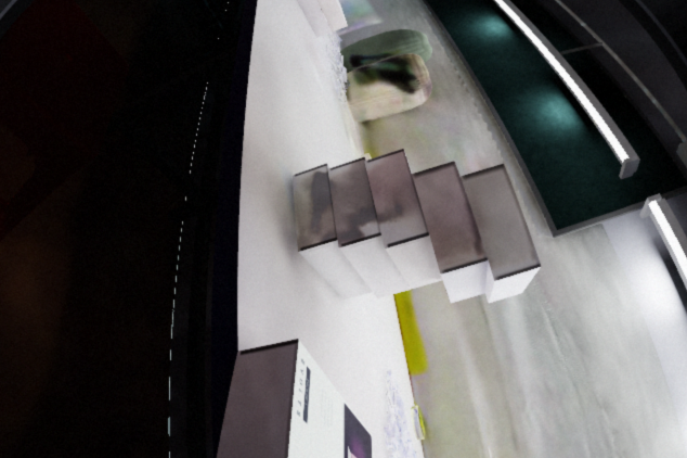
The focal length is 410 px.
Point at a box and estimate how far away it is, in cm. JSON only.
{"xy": [450, 198], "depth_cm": 42.0}
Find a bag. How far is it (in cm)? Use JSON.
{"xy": [390, 78], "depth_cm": 130.8}
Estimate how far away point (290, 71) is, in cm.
69.6
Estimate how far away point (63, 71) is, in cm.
53.5
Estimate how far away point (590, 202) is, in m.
1.025
